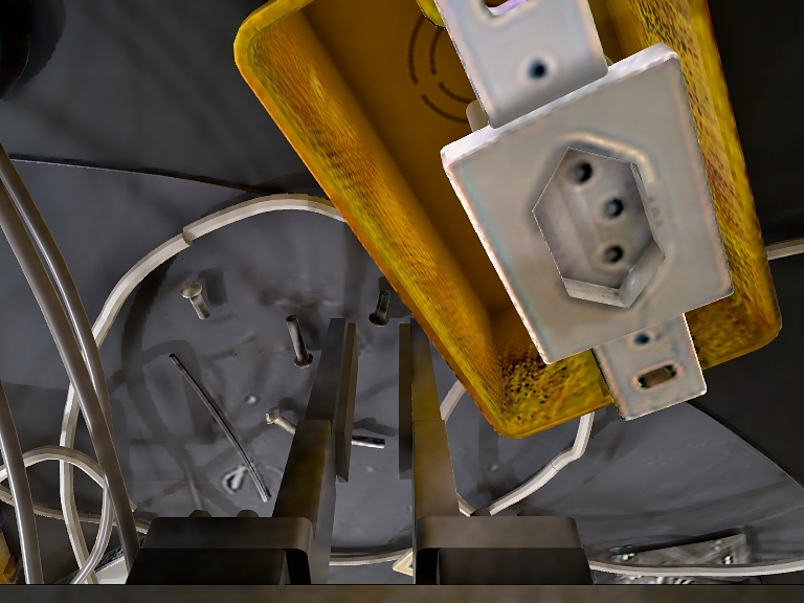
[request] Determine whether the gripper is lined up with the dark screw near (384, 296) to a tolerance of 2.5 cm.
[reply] yes
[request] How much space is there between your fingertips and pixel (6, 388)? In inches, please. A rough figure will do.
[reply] 5 in
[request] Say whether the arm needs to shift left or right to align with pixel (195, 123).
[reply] left
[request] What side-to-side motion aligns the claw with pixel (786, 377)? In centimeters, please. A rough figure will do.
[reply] 13 cm to the right
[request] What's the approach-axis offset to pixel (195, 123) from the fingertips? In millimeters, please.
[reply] 7 mm
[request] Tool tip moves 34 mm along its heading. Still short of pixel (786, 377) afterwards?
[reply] no
